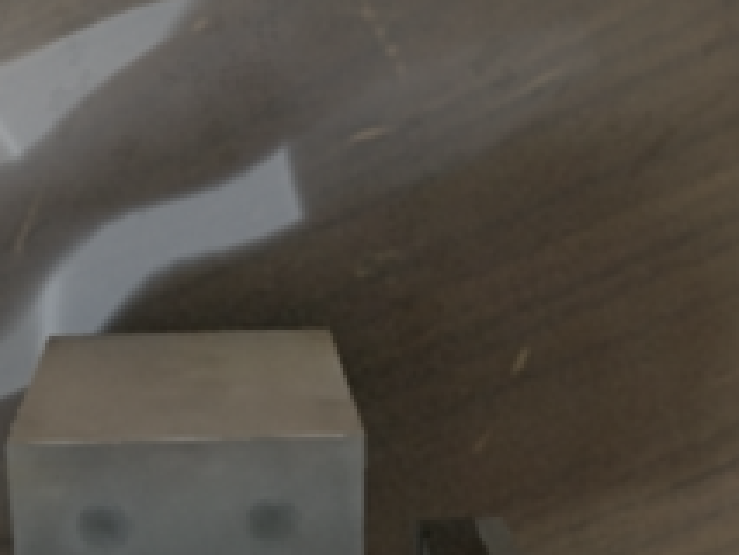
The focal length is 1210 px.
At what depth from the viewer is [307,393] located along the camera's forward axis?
19.4cm

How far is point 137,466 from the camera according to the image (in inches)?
6.88

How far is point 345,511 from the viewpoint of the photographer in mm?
181

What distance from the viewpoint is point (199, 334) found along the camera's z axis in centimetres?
22.3

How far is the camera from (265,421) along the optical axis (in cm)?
18.2

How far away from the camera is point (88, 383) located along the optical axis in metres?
0.197

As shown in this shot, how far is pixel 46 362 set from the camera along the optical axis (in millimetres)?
207

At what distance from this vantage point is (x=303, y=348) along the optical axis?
0.217 metres
